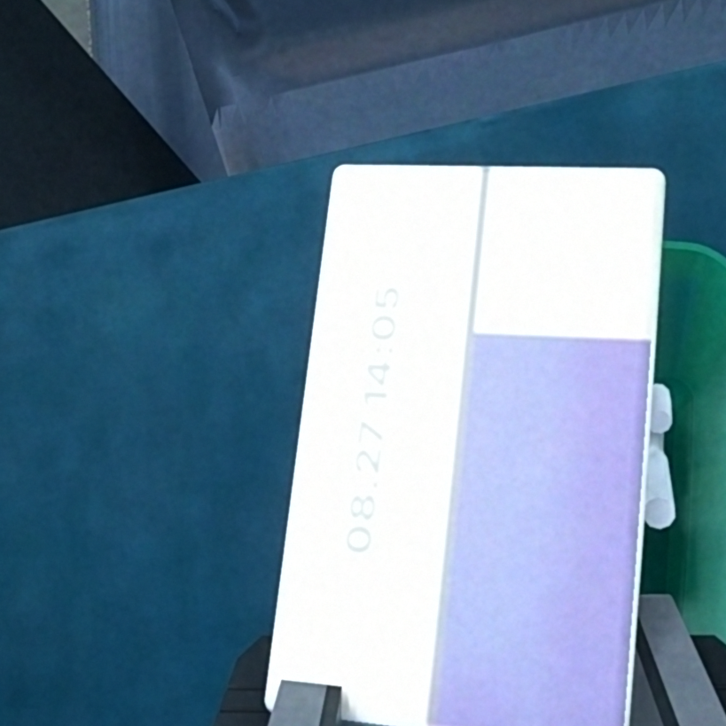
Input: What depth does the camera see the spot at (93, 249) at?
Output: 10.4 inches
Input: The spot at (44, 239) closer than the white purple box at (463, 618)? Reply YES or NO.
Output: NO
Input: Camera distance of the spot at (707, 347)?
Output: 7.2 inches
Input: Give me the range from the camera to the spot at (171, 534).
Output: 9.3 inches
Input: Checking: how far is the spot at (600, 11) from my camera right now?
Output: 17.1 inches
